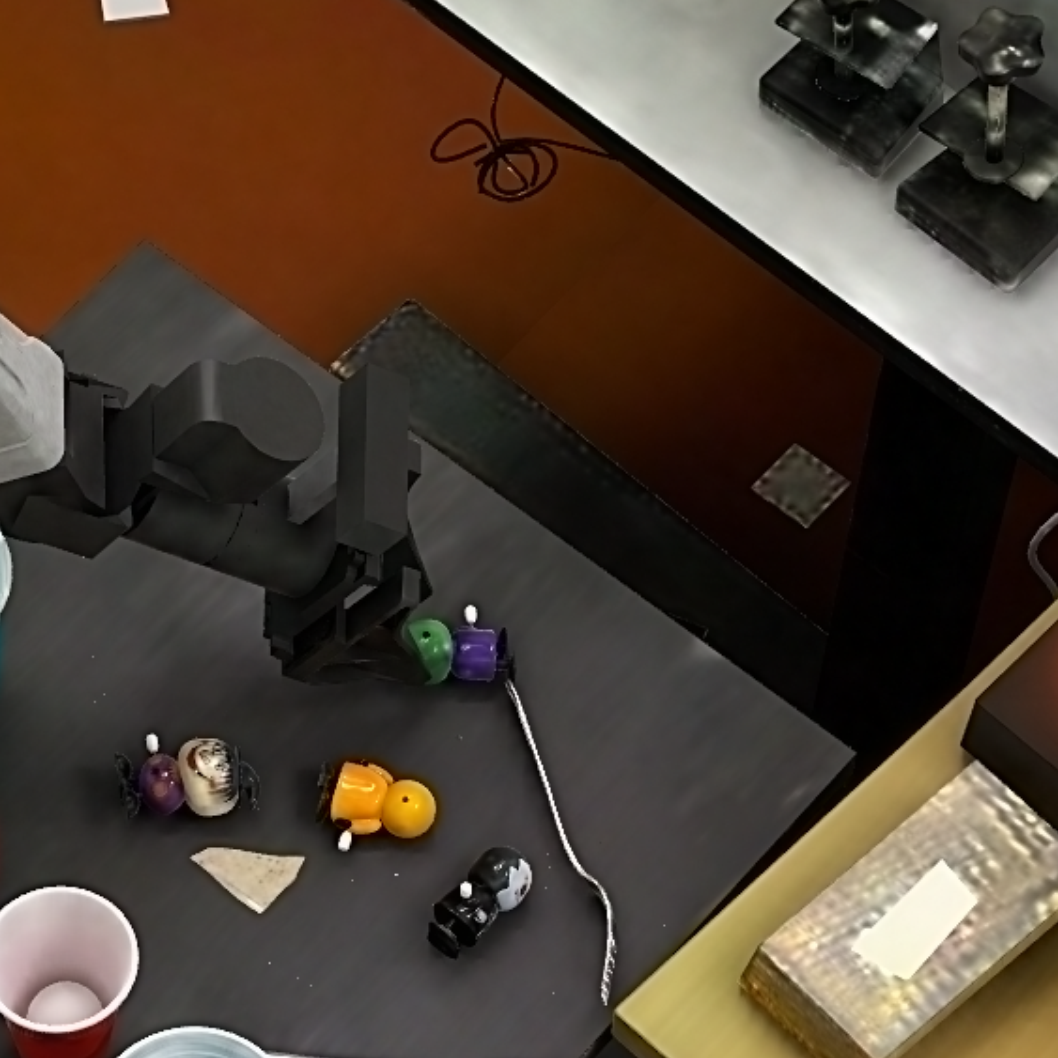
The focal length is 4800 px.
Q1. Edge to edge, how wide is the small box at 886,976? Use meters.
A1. 0.09

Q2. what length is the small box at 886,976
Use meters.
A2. 0.17

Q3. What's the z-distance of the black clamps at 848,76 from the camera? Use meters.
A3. 2.75

